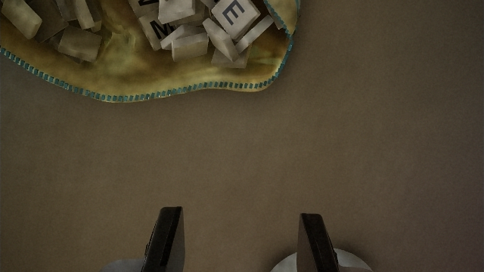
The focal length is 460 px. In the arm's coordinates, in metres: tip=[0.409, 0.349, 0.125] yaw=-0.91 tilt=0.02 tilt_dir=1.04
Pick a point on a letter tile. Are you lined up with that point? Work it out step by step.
Letter tile: pixel (87, 18)
Spot straight below the gripper: (240, 119)
Gap right in the picture ≈ -0.075 m
Gap up in the picture ≈ 0.061 m
Picture right, in the arm's axes = (cos(yaw), sin(yaw)) = (cos(-0.91), sin(-0.91)) = (0.614, -0.790)
Picture up, in the arm's axes = (-sin(yaw), cos(yaw)) = (0.790, 0.614)
Move = gap right × picture right + gap up × picture up = -0.075 × (0.614, -0.790) + 0.061 × (0.790, 0.614) = (0.002, 0.097) m
New position = tip + move = (0.409, 0.349) + (0.002, 0.097) = (0.411, 0.446) m
Length of the move = √(0.002² + 0.097²) = 0.097 m
Lined up (within 0.02 m)? 0.097 ≥ 0.02, so no
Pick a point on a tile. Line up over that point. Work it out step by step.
Tile: pixel (229, 14)
Spot straight below the gripper: (240, 119)
Gap right in the picture ≈ -0.006 m
Gap up in the picture ≈ 0.063 m
Picture right, in the arm's axes = (cos(yaw), sin(yaw)) = (cos(-0.91), sin(-0.91)) = (0.614, -0.790)
Picture up, in the arm's axes = (-sin(yaw), cos(yaw)) = (0.790, 0.614)
Move = gap right × picture right + gap up × picture up = -0.006 × (0.614, -0.790) + 0.063 × (0.790, 0.614) = (0.046, 0.043) m
New position = tip + move = (0.409, 0.349) + (0.046, 0.043) = (0.455, 0.392) m
Length of the move = √(0.046² + 0.043²) = 0.063 m
Lined up already (within 0.02 m)? 0.063 ≥ 0.02, so no
